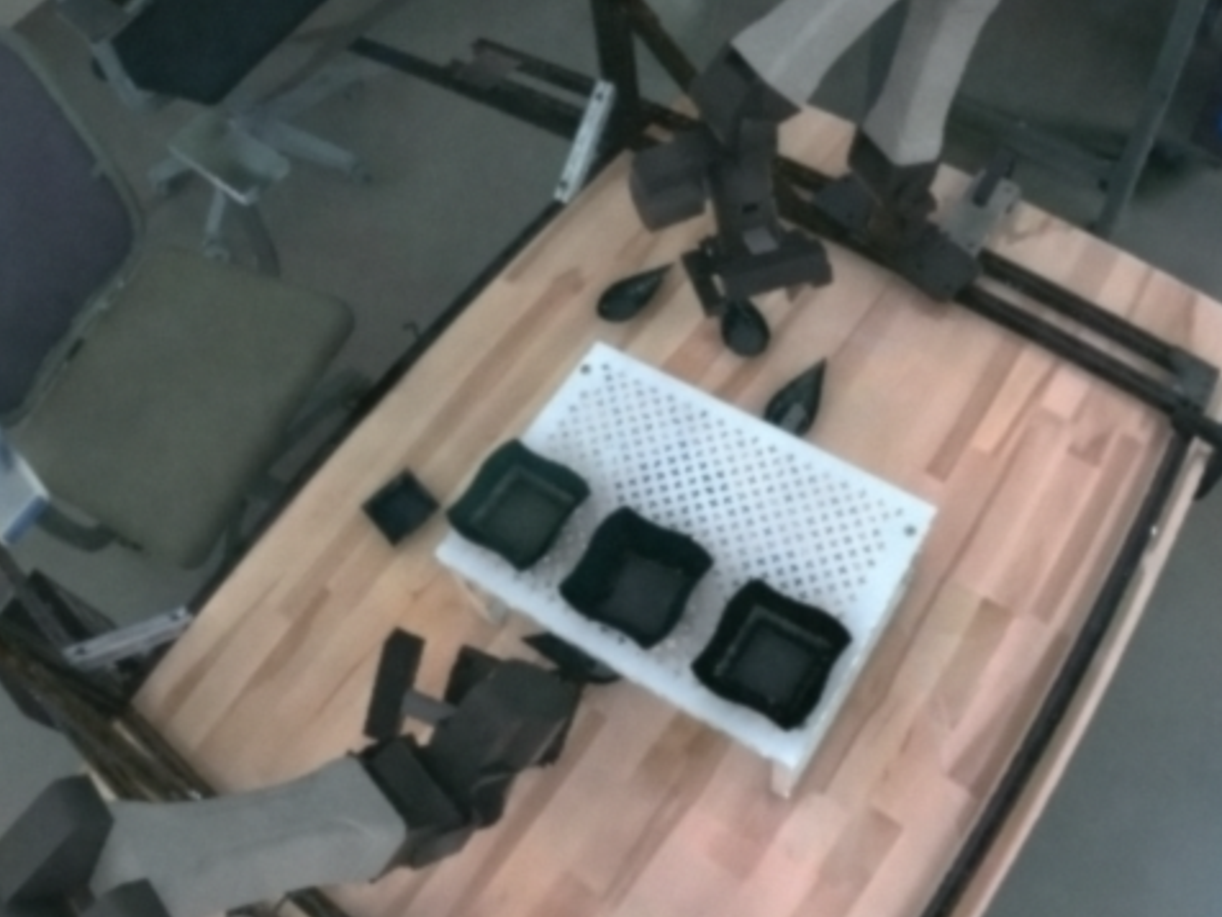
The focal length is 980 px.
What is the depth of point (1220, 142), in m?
2.249
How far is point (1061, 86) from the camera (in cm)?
242.2
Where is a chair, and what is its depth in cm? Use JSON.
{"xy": [34, 209], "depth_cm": 125.6}
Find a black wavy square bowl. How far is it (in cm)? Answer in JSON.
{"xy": [619, 563], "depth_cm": 72.4}
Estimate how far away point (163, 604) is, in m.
1.786
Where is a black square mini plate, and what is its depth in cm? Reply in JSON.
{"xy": [386, 504], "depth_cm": 92.6}
